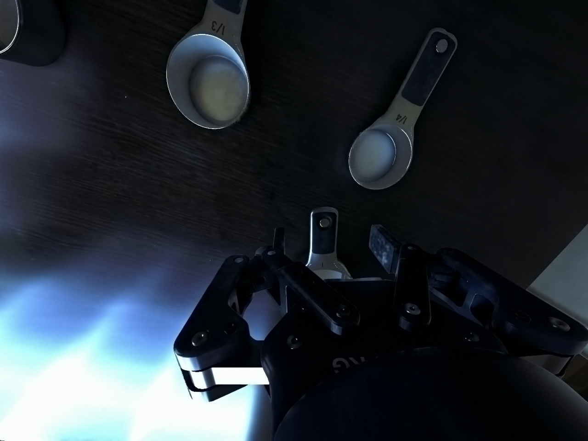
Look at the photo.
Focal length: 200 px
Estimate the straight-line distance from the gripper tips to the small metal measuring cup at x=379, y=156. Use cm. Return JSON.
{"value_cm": 10.4}

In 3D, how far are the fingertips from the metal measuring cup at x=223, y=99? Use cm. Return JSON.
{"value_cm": 15.5}

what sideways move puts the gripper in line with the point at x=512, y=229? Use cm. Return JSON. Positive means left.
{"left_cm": -24.1}

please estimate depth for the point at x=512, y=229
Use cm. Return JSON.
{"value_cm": 24.3}

